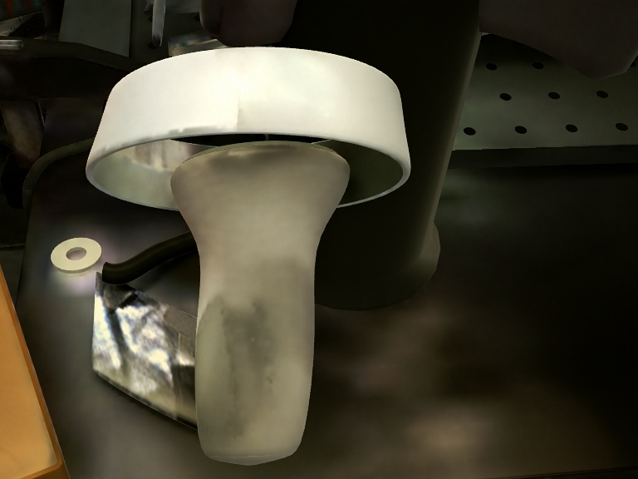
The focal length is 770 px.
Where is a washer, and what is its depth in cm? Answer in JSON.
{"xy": [65, 263], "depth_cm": 32.8}
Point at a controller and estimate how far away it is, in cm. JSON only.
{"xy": [255, 186], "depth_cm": 21.1}
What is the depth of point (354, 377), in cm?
29.8
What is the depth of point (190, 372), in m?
0.290
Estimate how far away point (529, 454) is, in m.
0.279
